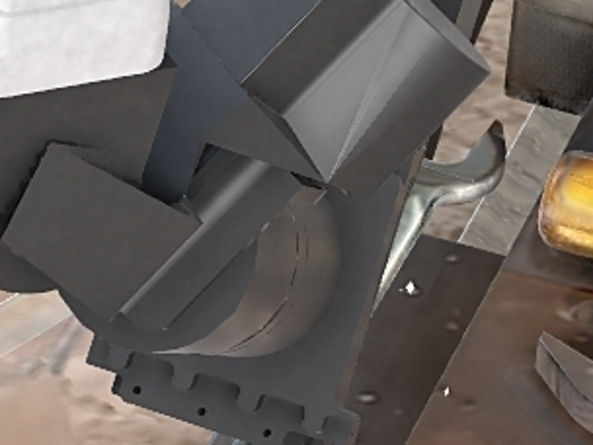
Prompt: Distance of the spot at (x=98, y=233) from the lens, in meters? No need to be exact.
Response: Approximately 1.2 meters

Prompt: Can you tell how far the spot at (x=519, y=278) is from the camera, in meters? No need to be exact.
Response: Approximately 1.5 meters

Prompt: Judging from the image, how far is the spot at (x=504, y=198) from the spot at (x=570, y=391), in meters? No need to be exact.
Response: Approximately 1.2 meters

